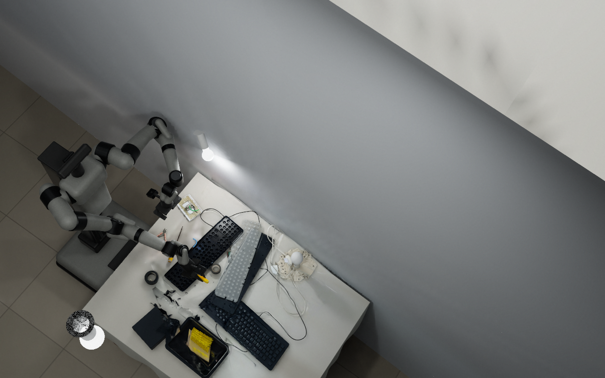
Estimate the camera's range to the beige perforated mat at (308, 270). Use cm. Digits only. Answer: 356
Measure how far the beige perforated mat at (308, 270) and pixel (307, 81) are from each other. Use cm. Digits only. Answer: 143
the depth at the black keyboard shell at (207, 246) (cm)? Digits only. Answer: 356
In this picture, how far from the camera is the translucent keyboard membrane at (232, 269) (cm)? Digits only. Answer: 351
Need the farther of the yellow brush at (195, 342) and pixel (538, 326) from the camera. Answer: yellow brush at (195, 342)
